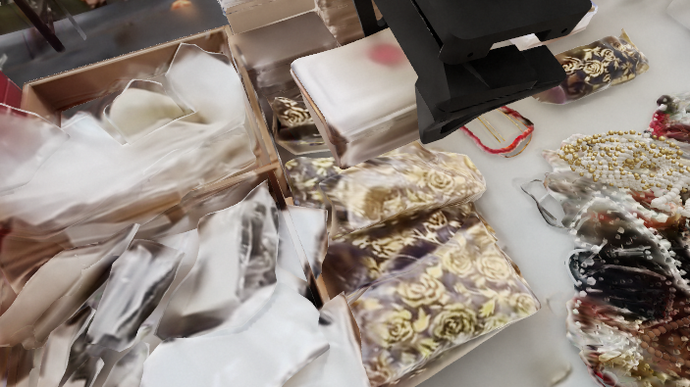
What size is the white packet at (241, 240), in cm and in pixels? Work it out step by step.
Actual size: about 11.5 cm
Opposite edges: (204, 334), (266, 179)
Size in the image = sqrt((266 - 204)^2 + (334 - 179)^2) = 167 px
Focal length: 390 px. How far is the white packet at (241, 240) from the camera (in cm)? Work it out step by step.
Depth = focal length * actual size / size in the image = 390 * 11.5 / 167 = 26.9 cm
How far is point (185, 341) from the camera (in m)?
0.248
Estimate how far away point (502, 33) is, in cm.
13.6
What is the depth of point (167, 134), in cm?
34.9
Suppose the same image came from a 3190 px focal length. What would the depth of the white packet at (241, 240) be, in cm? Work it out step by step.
Depth = focal length * actual size / size in the image = 3190 * 11.5 / 167 = 219.7 cm
